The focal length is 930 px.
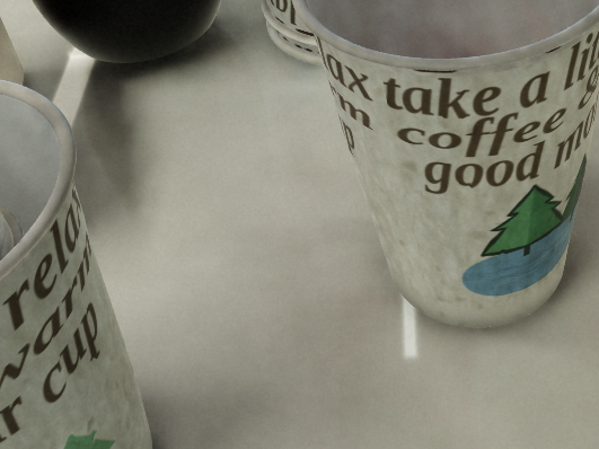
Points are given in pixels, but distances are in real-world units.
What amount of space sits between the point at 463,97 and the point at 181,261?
15.3 centimetres

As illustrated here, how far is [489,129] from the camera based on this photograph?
223 millimetres

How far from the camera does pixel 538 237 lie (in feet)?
0.866

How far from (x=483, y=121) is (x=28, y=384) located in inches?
4.68

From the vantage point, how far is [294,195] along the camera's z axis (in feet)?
1.154

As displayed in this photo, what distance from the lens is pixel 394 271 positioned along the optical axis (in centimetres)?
29.9

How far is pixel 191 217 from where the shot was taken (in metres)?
0.353

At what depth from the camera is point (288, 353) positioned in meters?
0.300

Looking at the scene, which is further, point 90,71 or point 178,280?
point 90,71

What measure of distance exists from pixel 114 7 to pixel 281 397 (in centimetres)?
18.3

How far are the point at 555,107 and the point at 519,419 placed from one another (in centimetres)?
9.7

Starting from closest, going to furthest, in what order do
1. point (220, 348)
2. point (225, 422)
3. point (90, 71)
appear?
1. point (225, 422)
2. point (220, 348)
3. point (90, 71)

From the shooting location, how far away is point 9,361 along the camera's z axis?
0.198 metres

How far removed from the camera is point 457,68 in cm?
20.5

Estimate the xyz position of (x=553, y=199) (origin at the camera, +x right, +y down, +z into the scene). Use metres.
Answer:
(0.071, -0.007, 0.253)

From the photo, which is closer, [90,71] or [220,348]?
[220,348]

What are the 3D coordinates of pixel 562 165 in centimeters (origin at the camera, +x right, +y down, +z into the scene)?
(7.0, -1.6, 24.3)

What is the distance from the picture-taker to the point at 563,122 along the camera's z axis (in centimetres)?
22.9

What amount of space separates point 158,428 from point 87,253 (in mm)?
89

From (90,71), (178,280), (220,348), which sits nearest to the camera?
(220,348)

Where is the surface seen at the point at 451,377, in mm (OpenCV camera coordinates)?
(47, 47, 283)
